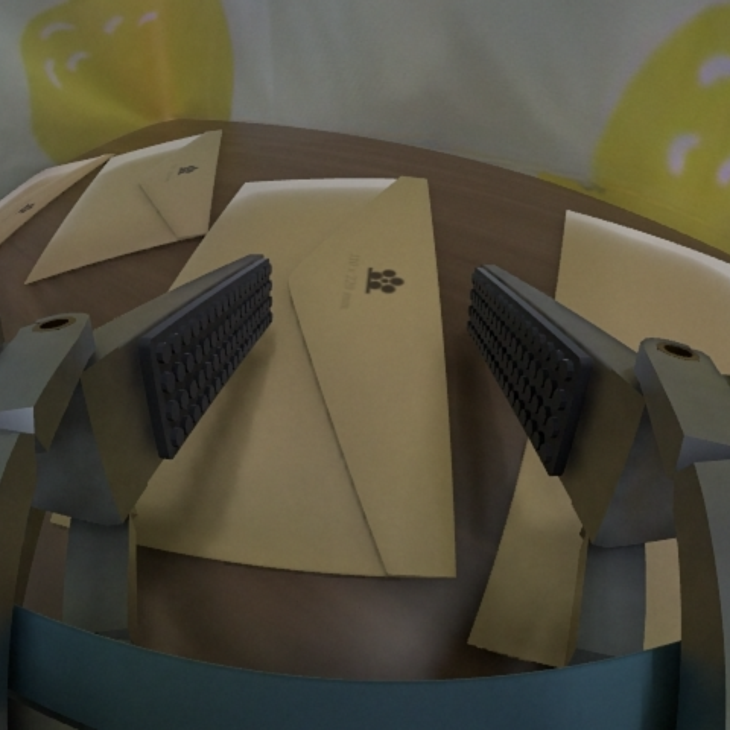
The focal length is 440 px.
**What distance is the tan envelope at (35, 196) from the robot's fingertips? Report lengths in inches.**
13.1 in

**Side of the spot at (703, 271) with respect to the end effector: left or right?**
Right

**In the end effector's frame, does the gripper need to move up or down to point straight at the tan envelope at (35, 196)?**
Up

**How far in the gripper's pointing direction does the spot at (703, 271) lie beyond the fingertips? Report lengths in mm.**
52 mm

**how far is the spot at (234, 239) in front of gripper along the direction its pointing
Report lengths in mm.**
68 mm

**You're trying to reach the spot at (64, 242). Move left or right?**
Left

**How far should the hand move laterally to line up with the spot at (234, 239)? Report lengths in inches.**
2.5 in left

